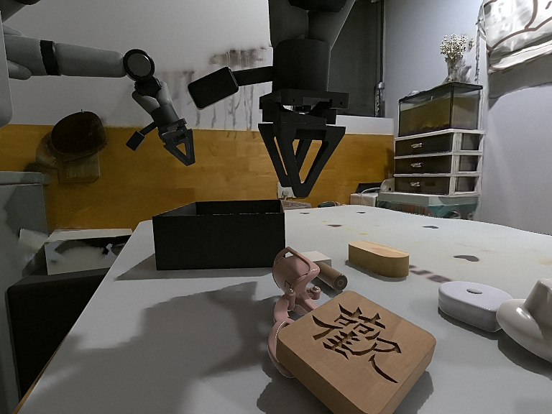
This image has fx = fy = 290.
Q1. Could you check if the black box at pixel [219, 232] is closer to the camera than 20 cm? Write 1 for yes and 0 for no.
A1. 0

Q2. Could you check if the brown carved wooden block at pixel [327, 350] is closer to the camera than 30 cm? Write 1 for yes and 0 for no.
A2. 1

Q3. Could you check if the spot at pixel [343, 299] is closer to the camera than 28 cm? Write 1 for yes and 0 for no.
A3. 1

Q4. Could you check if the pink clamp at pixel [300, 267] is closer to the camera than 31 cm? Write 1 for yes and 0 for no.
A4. 1

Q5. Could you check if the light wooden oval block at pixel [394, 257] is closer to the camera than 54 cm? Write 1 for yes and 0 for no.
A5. 1

